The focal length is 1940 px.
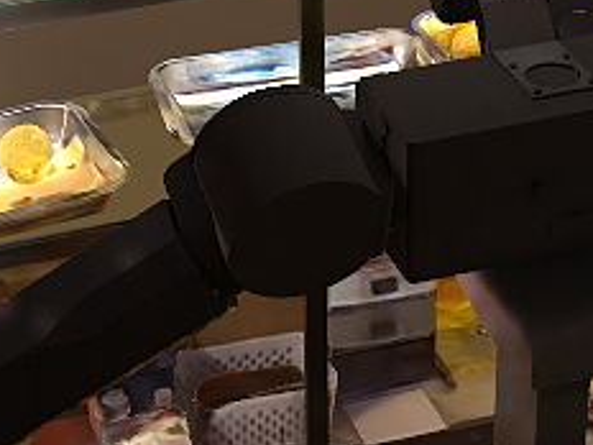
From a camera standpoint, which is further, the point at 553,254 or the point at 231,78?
the point at 231,78

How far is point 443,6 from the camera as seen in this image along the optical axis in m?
1.474

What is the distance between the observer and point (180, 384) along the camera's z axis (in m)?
2.066

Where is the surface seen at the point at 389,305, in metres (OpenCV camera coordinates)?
(0.101, 0.090, 2.118)

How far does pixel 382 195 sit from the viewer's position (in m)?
1.368

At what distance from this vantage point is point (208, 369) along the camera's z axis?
2148mm

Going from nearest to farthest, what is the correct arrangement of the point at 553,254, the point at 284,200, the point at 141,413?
1. the point at 284,200
2. the point at 553,254
3. the point at 141,413

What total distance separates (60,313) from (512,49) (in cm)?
38.8

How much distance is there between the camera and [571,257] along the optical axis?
1.432 metres

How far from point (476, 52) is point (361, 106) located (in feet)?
2.165

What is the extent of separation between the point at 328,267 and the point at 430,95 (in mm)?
143

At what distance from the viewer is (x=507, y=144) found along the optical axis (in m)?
1.371

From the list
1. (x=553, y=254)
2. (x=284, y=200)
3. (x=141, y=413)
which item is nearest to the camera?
(x=284, y=200)

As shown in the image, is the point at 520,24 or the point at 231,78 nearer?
the point at 520,24

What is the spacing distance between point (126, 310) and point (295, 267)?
12.5 cm

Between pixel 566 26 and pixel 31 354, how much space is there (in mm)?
661

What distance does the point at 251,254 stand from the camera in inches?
53.90

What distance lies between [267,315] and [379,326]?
0.127 metres

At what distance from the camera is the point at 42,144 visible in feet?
6.254

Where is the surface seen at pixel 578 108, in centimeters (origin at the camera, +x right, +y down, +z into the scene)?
(19.8, -8.0, 138.2)

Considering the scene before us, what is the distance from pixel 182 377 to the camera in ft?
7.020

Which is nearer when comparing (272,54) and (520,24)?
(520,24)

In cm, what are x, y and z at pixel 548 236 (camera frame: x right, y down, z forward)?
(18.2, 1.0, 142.4)
